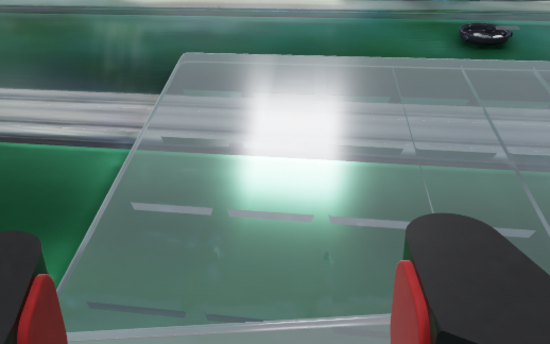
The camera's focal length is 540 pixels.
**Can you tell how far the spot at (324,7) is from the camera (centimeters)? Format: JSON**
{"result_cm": 60.7}

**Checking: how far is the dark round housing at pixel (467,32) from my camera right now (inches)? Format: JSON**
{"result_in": 21.6}

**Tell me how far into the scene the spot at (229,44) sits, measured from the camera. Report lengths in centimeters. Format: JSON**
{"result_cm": 53.6}

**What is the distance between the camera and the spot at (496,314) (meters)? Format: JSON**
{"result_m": 0.126}

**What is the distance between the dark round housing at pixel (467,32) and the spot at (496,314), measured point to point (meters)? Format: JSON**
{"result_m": 0.477}

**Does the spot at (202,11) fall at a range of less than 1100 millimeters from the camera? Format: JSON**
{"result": true}

